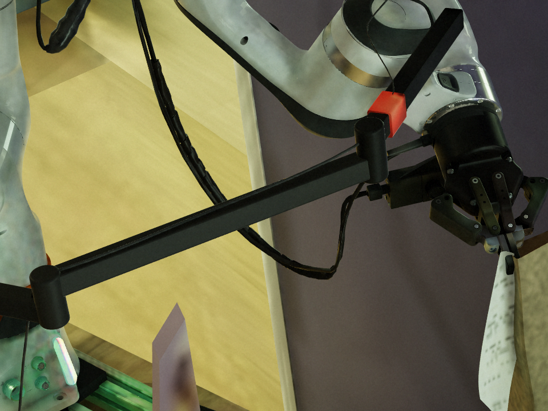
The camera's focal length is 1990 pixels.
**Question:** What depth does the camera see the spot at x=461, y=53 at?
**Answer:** 6.9ft

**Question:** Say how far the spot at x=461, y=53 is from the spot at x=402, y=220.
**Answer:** 2.5ft

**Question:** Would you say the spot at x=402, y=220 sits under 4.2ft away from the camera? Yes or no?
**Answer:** no

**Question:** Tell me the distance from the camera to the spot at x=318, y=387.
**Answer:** 10.9ft

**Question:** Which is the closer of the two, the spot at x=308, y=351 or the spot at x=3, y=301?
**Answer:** the spot at x=3, y=301

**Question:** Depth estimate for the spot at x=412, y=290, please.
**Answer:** 9.6ft

